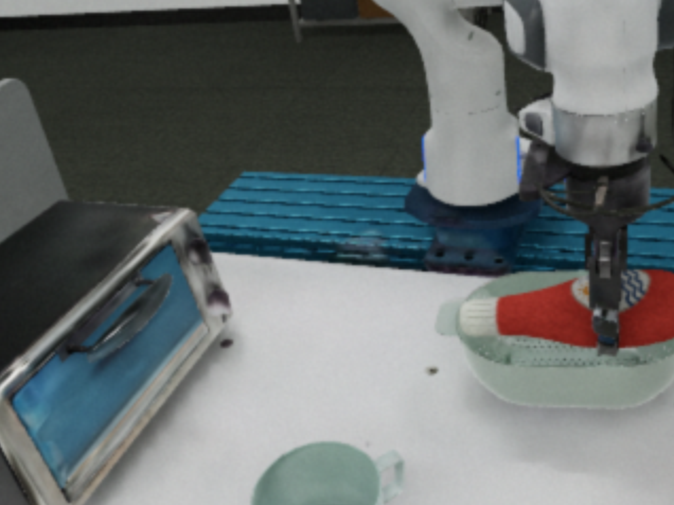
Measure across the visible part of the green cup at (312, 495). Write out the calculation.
True size ≈ 14.4 cm
Endpoints: (252, 495), (395, 495)
Size in pixels = 395 - 252 = 143 px
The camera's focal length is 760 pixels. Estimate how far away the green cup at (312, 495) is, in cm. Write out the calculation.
Depth = focal length · true size / size in pixels = 760 · 14.4 / 143 = 76.5 cm
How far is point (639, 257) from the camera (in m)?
1.122
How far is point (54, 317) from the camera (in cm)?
83.0
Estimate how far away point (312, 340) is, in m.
1.057
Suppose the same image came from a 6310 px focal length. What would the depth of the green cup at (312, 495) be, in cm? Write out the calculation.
Depth = focal length · true size / size in pixels = 6310 · 14.4 / 143 = 635.4 cm
